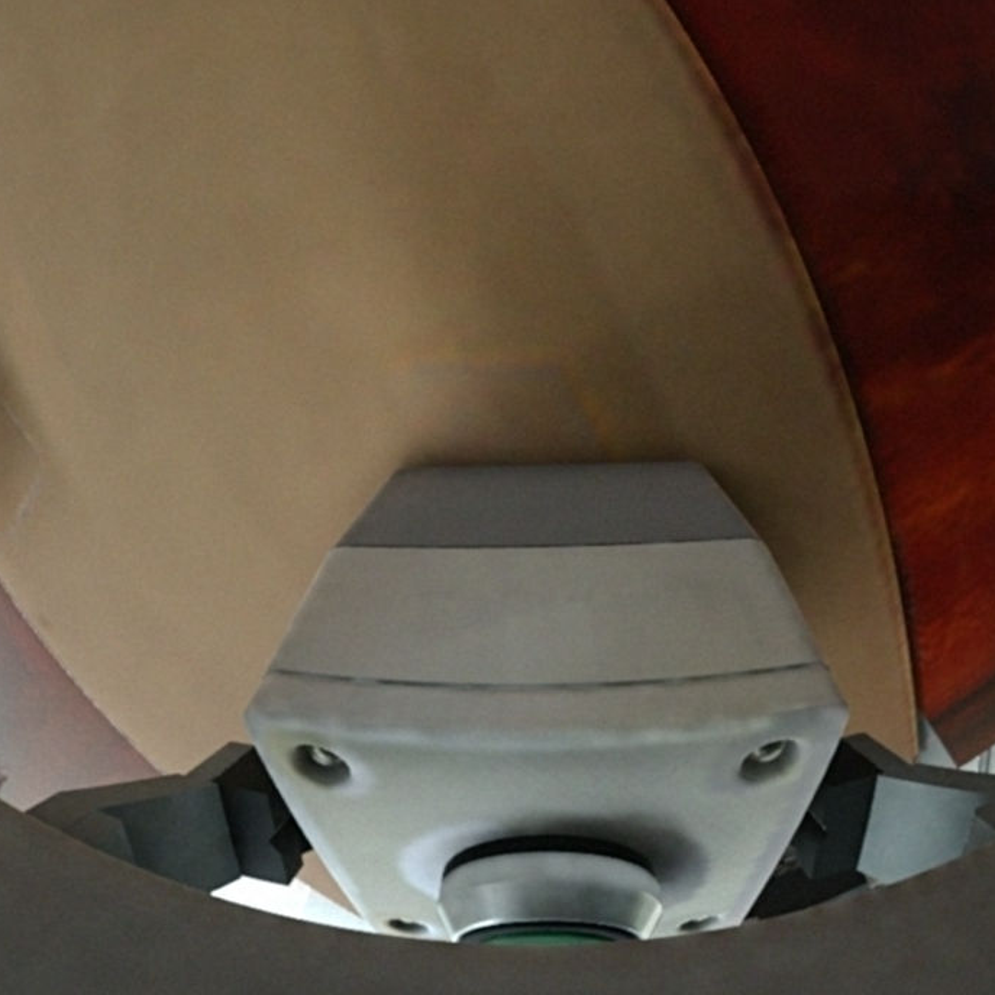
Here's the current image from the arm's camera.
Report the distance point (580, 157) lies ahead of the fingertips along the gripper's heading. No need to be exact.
Still 0.01 m.
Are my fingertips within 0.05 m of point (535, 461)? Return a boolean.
False
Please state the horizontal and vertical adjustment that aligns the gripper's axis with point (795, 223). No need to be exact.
Go 0.06 m to the right and 0.11 m up.
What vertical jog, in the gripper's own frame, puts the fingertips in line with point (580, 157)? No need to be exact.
Estimate: 0.12 m up.
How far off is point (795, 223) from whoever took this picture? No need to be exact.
Somewhere near 0.11 m.
